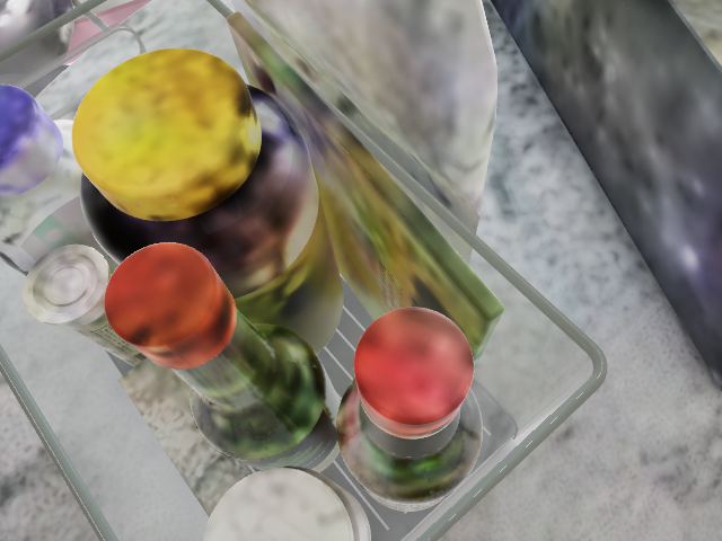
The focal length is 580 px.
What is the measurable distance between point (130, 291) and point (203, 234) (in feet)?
0.179

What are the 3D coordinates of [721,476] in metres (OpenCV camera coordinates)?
(0.170, 0.097, 0.272)

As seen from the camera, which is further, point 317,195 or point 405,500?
point 317,195

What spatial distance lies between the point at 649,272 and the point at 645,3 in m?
0.137

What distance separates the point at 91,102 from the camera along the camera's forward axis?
0.577 feet

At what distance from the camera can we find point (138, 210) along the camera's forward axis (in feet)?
0.556

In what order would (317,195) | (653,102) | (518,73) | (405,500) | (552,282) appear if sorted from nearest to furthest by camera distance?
(405,500), (317,195), (653,102), (552,282), (518,73)

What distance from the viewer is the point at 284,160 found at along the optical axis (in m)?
0.188

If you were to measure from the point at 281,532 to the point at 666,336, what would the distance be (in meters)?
0.225

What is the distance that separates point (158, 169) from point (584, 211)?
25.2 cm

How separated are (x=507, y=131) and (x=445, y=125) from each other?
9.17 inches

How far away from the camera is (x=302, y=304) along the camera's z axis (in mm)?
241

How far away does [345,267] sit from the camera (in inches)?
11.32

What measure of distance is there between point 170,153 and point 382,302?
0.382 ft

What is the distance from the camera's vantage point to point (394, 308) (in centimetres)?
23.6

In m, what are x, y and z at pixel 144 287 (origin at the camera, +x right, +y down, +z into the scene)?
(-0.047, 0.004, 0.125)

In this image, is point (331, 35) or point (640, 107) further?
point (640, 107)

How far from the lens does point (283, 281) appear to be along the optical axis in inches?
8.35

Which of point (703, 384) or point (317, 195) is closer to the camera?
point (317, 195)

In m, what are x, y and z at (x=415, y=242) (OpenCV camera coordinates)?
(0.015, -0.008, 0.162)

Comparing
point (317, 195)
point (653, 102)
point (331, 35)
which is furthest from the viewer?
point (653, 102)

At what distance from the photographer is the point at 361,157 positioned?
6.62 inches

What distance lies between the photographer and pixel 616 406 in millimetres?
288
